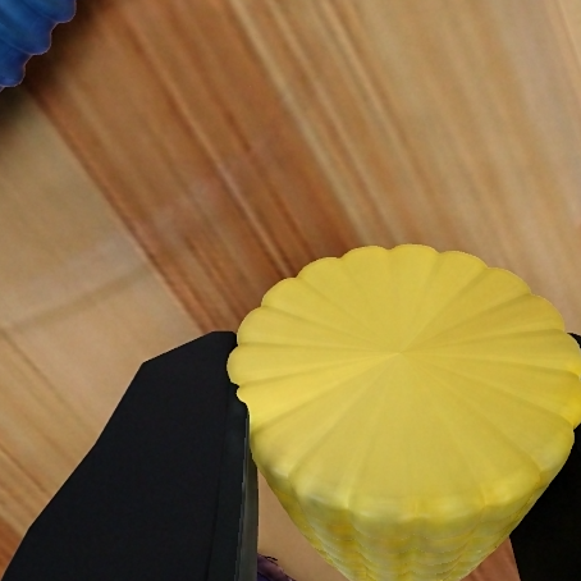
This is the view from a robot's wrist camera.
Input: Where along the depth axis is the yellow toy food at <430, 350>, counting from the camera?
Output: 68 millimeters
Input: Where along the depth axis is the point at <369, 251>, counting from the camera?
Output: 78 millimeters
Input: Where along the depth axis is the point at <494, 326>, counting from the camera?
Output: 69 millimeters
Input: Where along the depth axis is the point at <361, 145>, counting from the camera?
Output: 102 millimeters
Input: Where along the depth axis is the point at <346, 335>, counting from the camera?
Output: 70 millimeters
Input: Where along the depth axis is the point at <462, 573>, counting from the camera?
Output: 73 millimeters
